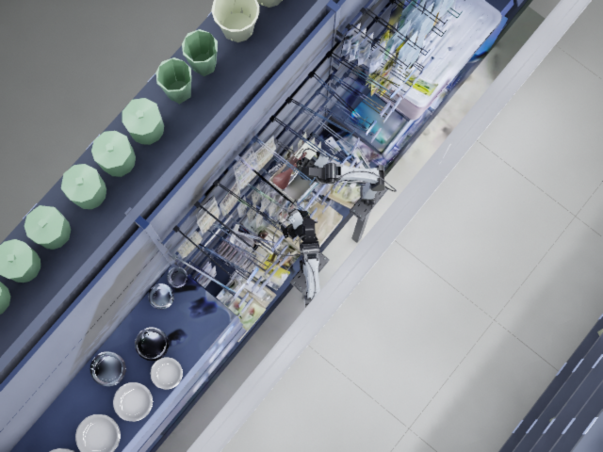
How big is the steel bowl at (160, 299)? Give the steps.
True span ≈ 12.3 cm
Opposite edges: (149, 290), (172, 302)
Apparent span = sqrt((172 - 149)^2 + (302 - 290)^2) = 26 px
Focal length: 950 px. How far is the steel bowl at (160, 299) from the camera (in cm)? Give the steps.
Depth = focal length * true span / apparent span = 950 * 12.3 / 26 = 449.4 cm
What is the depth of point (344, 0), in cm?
404.4
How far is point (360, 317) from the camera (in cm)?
551.1
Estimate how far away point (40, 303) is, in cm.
406.3
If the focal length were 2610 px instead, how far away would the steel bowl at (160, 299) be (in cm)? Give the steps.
Depth = focal length * true span / apparent span = 2610 * 12.3 / 26 = 1234.7 cm
